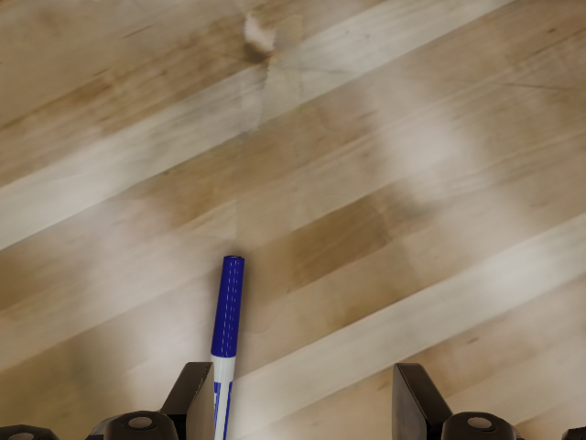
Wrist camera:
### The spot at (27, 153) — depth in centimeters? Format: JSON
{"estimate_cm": 28.5}

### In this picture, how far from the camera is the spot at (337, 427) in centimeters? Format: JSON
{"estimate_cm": 28.8}

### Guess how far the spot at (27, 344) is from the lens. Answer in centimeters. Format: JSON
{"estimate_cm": 28.7}

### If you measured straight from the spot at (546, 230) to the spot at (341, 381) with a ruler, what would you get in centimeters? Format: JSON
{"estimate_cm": 12.2}

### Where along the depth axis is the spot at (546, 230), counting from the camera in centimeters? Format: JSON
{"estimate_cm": 28.6}

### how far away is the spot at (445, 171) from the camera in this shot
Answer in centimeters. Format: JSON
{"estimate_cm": 28.5}

